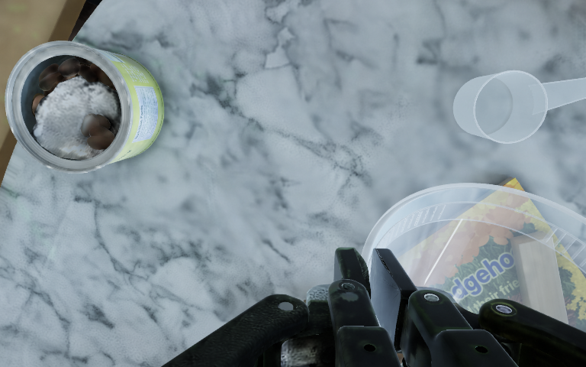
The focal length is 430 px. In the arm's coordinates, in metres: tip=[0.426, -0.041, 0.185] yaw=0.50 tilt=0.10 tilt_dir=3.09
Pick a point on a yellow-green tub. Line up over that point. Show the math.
Yellow-green tub: pixel (135, 138)
Where the gripper would land: (341, 183)
Gap right in the image ≈ -0.147 m
Gap up in the image ≈ 0.034 m
Image right, in the arm's axes = (cos(yaw), sin(yaw)) = (cos(0.50), sin(0.50)) = (0.878, 0.479)
Image up, in the arm's axes = (-sin(yaw), cos(yaw)) = (-0.479, 0.878)
Move = gap right × image right + gap up × image up = -0.147 × (0.878, 0.479) + 0.034 × (-0.479, 0.878) = (-0.145, -0.041) m
New position = tip + move = (0.426, -0.041) + (-0.145, -0.041) = (0.281, -0.082) m
Length of the move = √((-0.145)² + (-0.041)²) = 0.151 m
Already lined up (within 0.02 m)? 0.151 ≥ 0.02, so no
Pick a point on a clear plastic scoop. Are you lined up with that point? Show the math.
Clear plastic scoop: pixel (504, 99)
Where the gripper would land: (341, 183)
Gap right in the image ≈ 0.118 m
Gap up in the image ≈ 0.070 m
Image right, in the arm's axes = (cos(yaw), sin(yaw)) = (cos(0.50), sin(0.50)) = (0.878, 0.479)
Image up, in the arm's axes = (-sin(yaw), cos(yaw)) = (-0.479, 0.878)
Move = gap right × image right + gap up × image up = 0.118 × (0.878, 0.479) + 0.070 × (-0.479, 0.878) = (0.070, 0.118) m
New position = tip + move = (0.426, -0.041) + (0.070, 0.118) = (0.496, 0.077) m
Length of the move = √(0.070² + 0.118²) = 0.137 m
Lined up (within 0.02 m)? 0.137 ≥ 0.02, so no
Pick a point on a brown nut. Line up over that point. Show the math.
Brown nut: pixel (69, 66)
Where the gripper would land: (341, 183)
Gap right in the image ≈ -0.192 m
Gap up in the image ≈ 0.081 m
Image right, in the arm's axes = (cos(yaw), sin(yaw)) = (cos(0.50), sin(0.50)) = (0.878, 0.479)
Image up, in the arm's axes = (-sin(yaw), cos(yaw)) = (-0.479, 0.878)
Move = gap right × image right + gap up × image up = -0.192 × (0.878, 0.479) + 0.081 × (-0.479, 0.878) = (-0.207, -0.021) m
New position = tip + move = (0.426, -0.041) + (-0.207, -0.021) = (0.219, -0.062) m
Length of the move = √((-0.207)² + (-0.021)²) = 0.208 m
Already lined up (within 0.02 m)? 0.208 ≥ 0.02, so no
